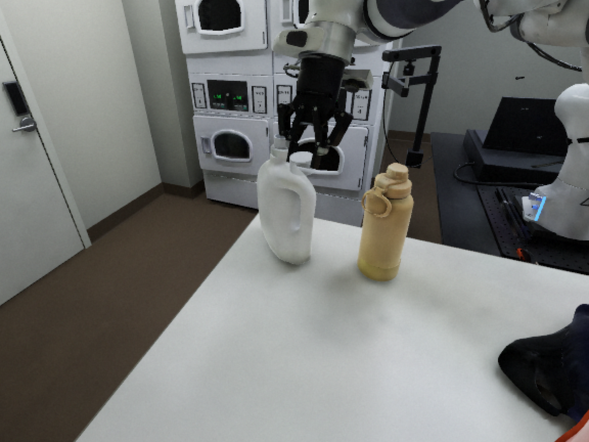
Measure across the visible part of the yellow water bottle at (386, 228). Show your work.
True span ~ 8.8 cm
Opposite edges: (363, 223), (406, 233)
Span in pixels = sqrt((406 - 363)**2 + (233 - 223)**2) = 44 px
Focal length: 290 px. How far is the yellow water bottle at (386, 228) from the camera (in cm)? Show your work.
Depth = focal length * true span / span in pixels = 290 * 8.8 / 44 = 58.0 cm
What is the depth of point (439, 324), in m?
0.559
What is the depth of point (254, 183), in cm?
239.7
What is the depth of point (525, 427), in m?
0.415
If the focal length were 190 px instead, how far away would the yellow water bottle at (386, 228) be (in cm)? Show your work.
Depth = focal length * true span / span in pixels = 190 * 8.8 / 44 = 38.0 cm
